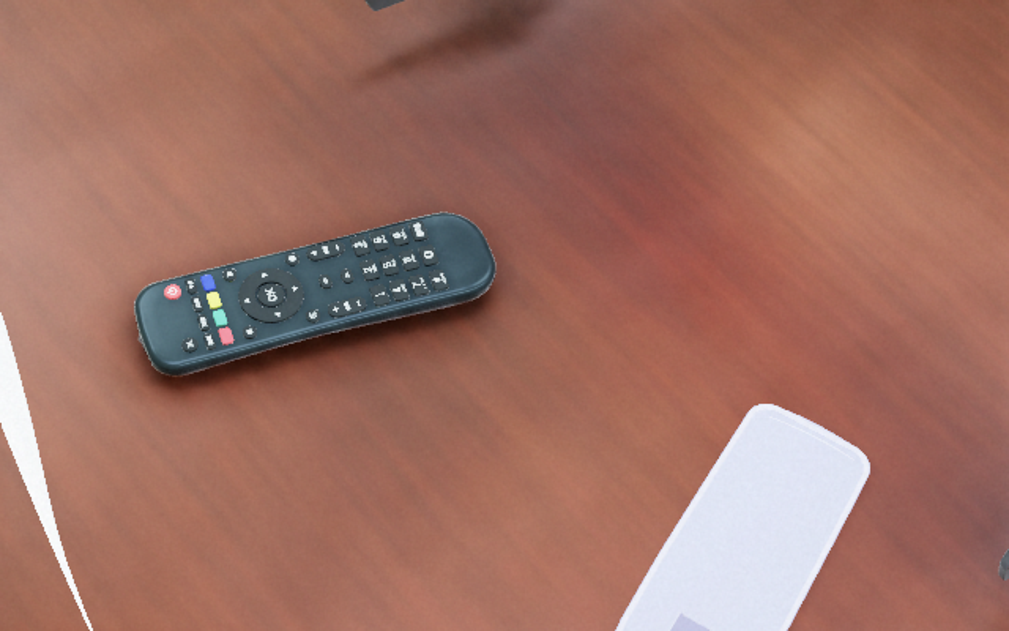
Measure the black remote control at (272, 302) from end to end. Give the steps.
Physical size ≈ 14.7 cm
Opposite edges: (138, 336), (490, 248)
Size in the image = √((490 − 138)² + (336 − 248)²) = 363 px
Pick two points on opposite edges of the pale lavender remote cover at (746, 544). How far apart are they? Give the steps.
Physical size ≈ 5.5 cm
Opposite edges: (686, 509), (811, 582)
Size in the image = √((811 − 686)² + (582 − 509)²) = 145 px
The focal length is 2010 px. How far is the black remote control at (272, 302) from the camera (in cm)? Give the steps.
Depth = focal length × physical size / size in the image = 2010 × 14.7 / 363 = 81.4 cm
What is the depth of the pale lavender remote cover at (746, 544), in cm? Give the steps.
Depth = focal length × physical size / size in the image = 2010 × 5.5 / 145 = 76.2 cm
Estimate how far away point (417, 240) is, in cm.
82.4
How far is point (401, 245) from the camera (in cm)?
82.2
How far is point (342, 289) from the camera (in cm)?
80.9
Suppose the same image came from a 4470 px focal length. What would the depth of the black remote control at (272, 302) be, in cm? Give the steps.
Depth = focal length × physical size / size in the image = 4470 × 14.7 / 363 = 181.0 cm
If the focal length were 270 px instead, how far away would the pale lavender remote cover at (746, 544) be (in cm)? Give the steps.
Depth = focal length × physical size / size in the image = 270 × 5.5 / 145 = 10.2 cm
